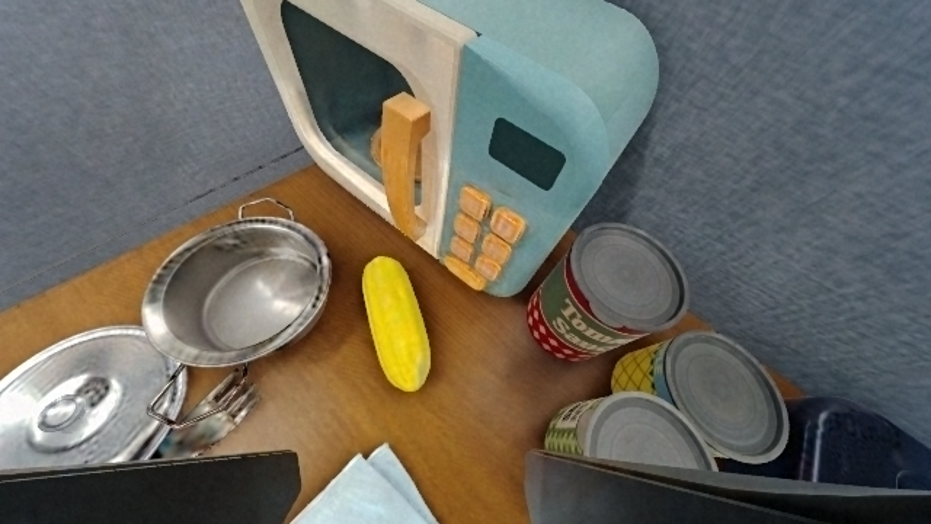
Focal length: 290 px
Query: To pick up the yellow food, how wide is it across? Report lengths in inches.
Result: 1.2 in
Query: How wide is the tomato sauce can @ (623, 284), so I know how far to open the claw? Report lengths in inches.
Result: 2.5 in
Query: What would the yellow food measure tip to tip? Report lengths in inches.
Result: 3.4 in
